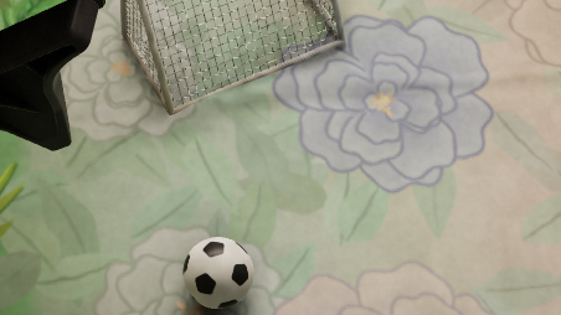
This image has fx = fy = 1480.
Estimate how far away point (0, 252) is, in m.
0.75
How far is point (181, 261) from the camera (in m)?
0.75
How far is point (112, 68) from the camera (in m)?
0.82
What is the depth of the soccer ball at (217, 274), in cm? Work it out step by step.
Physical size: about 3.5 cm
Edges: (217, 237), (217, 308)
Size in pixels = 308 - 237 = 71 px
Depth = focal length * physical size / size in pixels = 1480 * 3.5 / 71 = 73.0 cm
